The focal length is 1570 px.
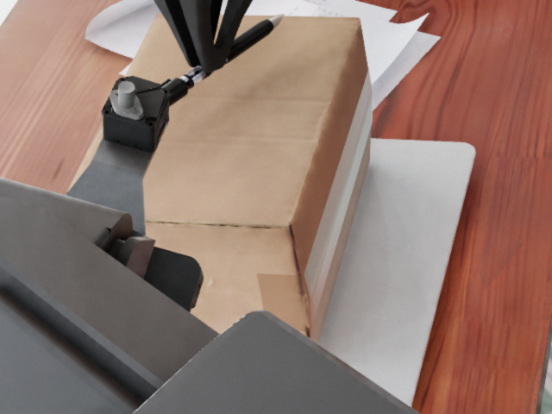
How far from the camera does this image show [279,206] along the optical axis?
880 millimetres

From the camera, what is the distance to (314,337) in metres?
0.93

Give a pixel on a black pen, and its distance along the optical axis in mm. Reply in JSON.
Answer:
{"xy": [247, 39], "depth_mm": 970}

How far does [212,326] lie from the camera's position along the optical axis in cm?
93.0

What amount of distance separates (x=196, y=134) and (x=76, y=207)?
32.6 centimetres

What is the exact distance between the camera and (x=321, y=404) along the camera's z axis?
0.43 meters

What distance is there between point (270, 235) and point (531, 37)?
1.395 feet

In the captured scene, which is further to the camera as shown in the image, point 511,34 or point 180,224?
point 511,34

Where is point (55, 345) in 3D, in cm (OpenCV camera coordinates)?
(-7.1, 4.5, 50.8)

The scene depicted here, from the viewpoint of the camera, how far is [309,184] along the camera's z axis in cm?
90.4

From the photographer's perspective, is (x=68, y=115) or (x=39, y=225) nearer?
(x=39, y=225)

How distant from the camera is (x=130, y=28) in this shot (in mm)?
1302

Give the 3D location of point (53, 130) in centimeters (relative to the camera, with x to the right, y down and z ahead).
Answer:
(-17.1, -5.9, 120.6)

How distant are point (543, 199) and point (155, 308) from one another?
22.89 inches

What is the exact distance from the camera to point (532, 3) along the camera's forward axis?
1.26 m

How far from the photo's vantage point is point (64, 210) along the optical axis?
61.6 centimetres

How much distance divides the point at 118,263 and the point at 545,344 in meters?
0.46

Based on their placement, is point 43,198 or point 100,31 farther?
point 100,31
